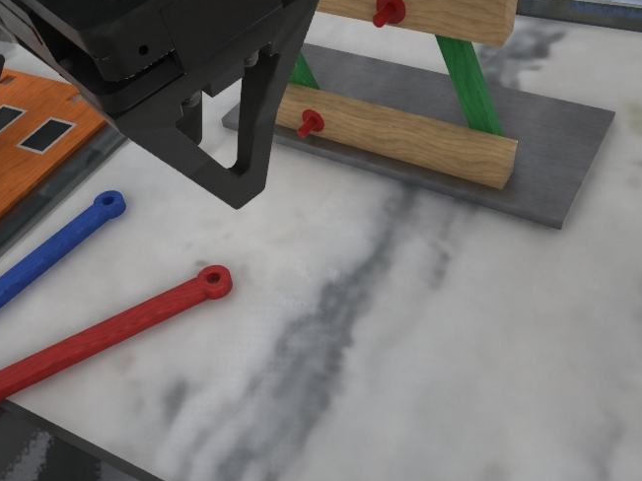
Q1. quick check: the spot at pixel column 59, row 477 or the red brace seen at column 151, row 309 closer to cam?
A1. The spot at pixel column 59, row 477.

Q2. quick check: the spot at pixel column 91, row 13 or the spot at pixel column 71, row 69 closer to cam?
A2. The spot at pixel column 91, row 13.

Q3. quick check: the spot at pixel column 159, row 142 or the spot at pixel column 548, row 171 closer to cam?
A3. The spot at pixel column 159, row 142.

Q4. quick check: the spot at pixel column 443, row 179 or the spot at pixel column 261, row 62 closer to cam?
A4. The spot at pixel column 261, row 62.

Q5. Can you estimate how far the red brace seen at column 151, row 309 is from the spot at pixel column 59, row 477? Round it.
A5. Approx. 0.11 meters.

